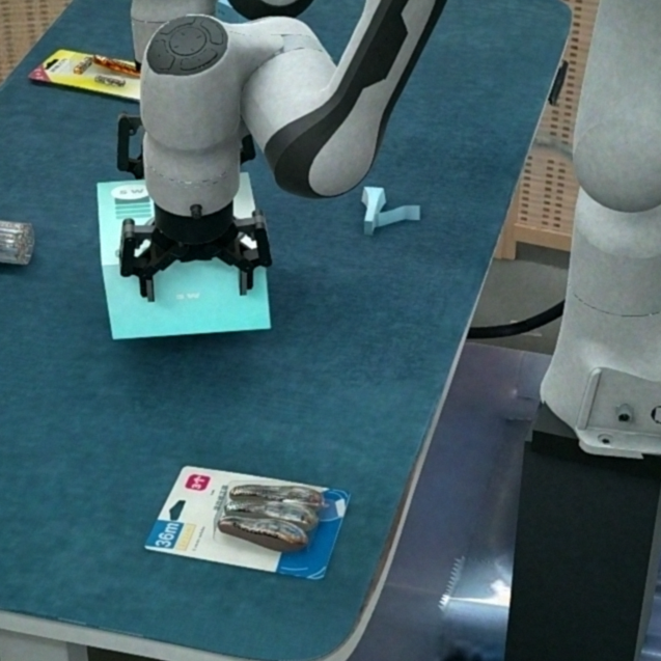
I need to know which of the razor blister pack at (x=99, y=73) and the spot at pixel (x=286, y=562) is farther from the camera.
razor blister pack at (x=99, y=73)
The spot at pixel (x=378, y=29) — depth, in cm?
146
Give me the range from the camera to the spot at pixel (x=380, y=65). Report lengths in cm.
148
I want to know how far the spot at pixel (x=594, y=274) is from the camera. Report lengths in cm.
167
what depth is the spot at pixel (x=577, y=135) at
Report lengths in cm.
154
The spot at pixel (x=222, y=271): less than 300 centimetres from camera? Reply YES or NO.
YES
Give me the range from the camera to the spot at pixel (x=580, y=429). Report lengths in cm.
175
